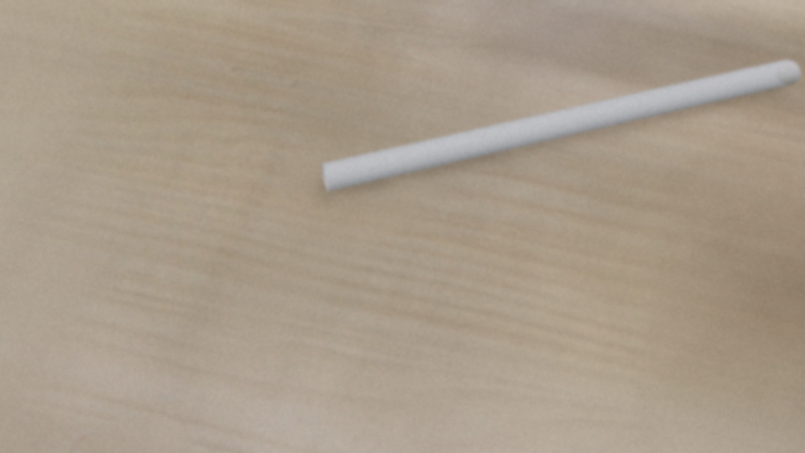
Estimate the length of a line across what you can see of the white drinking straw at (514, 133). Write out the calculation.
Real span: about 22.5 cm
Edges: (323, 178), (799, 68)
Apparent span = sqrt((799 - 323)^2 + (178 - 68)^2) = 489 px
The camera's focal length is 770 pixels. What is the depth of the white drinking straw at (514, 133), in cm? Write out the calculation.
Depth = focal length * real span / apparent span = 770 * 22.5 / 489 = 35.4 cm
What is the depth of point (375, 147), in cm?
34.0
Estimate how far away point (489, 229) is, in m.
0.319
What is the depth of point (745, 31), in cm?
38.2
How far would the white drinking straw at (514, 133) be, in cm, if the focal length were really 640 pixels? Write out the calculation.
Depth = focal length * real span / apparent span = 640 * 22.5 / 489 = 29.4 cm
